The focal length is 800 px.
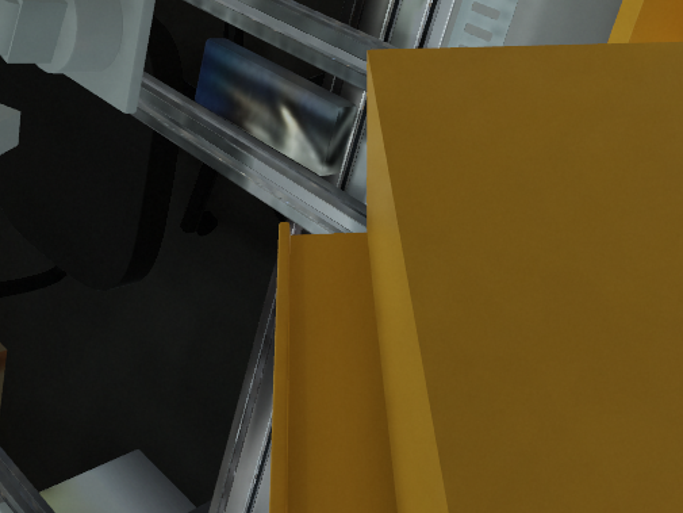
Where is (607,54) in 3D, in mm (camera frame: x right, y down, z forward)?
(26, -20, 77)

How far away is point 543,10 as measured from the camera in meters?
0.470

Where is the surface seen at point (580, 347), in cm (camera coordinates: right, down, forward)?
(1.2, 0.5, 4.1)

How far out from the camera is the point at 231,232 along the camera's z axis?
6.035 ft

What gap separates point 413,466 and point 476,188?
0.019 meters

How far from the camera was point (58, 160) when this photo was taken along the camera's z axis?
4.421 feet

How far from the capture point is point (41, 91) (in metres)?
1.346

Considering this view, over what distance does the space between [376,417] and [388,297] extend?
1.2 cm

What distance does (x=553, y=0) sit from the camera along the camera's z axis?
46.4 cm

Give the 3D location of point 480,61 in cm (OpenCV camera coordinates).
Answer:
(1.3, -1.9, 7.6)

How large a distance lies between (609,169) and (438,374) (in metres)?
0.026

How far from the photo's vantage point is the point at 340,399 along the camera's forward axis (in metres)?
0.068

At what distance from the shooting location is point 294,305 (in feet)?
0.259

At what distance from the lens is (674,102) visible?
2.63 inches

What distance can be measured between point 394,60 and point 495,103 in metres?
0.014

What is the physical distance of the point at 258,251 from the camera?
1.792 metres
